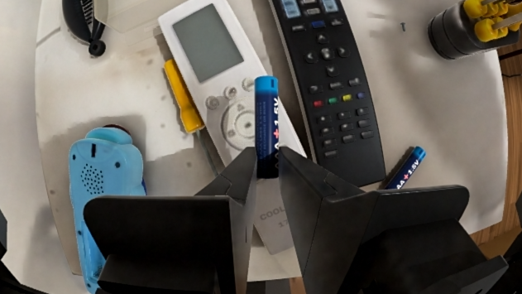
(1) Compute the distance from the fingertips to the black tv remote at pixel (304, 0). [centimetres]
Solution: Approx. 11.5 centimeters
